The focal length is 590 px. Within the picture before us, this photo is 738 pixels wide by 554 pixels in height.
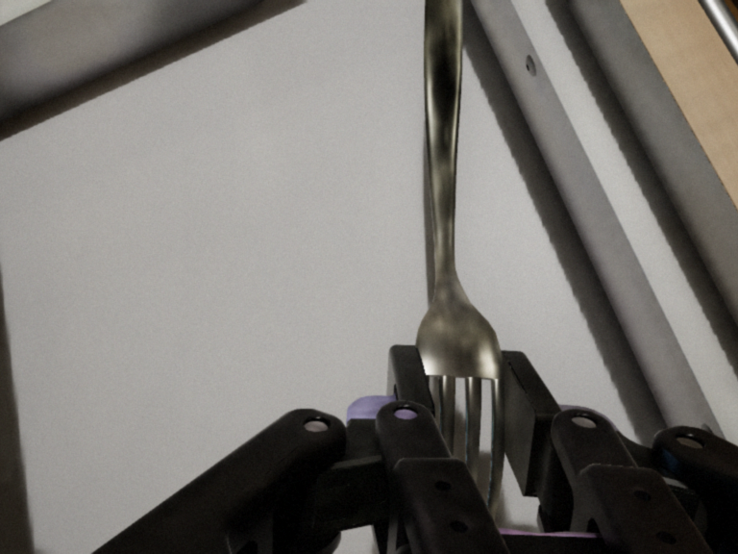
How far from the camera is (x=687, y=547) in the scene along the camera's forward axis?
0.270ft

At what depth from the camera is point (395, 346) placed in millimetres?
161

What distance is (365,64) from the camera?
0.918 feet

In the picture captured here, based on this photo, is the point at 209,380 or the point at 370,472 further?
the point at 209,380

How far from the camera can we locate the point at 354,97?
0.28 metres

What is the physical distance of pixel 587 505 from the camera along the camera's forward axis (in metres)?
0.10

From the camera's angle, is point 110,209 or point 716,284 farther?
point 110,209

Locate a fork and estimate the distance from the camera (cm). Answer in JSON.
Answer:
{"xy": [458, 351], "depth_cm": 16.1}

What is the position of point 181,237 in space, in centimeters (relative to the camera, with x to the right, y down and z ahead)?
(-8.9, -1.9, 27.8)

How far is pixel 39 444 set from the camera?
267 mm

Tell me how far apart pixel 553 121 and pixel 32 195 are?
0.26m

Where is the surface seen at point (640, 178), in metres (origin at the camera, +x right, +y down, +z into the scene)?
(0.084, -0.031, 0.188)

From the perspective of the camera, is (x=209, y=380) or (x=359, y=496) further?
(x=209, y=380)

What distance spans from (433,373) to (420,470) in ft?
0.21

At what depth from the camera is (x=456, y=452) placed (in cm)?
22.9

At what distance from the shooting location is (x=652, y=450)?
11.9 centimetres

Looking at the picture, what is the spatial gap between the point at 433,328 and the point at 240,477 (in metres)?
0.08

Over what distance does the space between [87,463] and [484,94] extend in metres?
0.24
